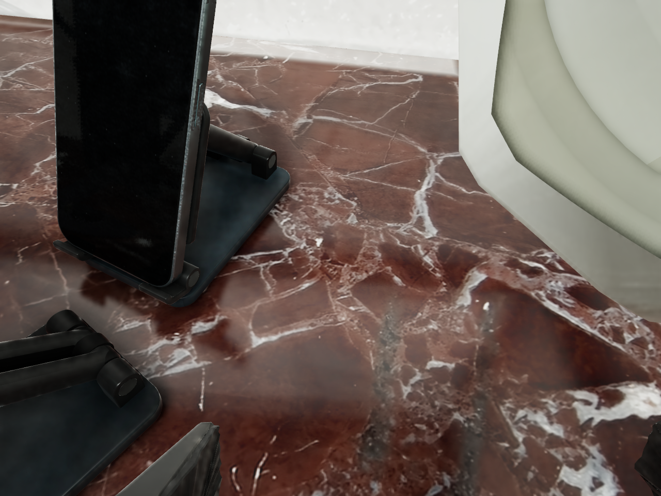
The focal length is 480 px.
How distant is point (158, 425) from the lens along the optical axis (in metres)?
0.209

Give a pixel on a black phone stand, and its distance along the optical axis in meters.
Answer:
(242, 178), 0.301 meters

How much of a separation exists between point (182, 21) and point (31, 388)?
14.1cm

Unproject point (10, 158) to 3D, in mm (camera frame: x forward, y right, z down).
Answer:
(309, -206, -58)

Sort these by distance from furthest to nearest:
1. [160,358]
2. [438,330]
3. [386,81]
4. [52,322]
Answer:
1. [386,81]
2. [438,330]
3. [160,358]
4. [52,322]

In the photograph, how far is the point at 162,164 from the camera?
0.663ft

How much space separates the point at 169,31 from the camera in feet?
0.582

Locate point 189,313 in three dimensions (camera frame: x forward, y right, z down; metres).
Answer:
(0.247, -0.072, 0.034)

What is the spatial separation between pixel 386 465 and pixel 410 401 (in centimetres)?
3.2

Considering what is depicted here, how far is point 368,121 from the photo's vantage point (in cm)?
37.0

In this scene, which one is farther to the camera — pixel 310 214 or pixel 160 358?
pixel 310 214

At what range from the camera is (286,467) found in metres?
0.203

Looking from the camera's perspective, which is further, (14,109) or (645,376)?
(14,109)

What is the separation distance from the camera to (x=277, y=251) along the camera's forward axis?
278 millimetres

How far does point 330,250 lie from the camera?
0.283 meters

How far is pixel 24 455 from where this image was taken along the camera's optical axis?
0.187 metres

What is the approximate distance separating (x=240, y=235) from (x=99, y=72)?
0.354 ft

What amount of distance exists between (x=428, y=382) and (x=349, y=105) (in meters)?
0.235
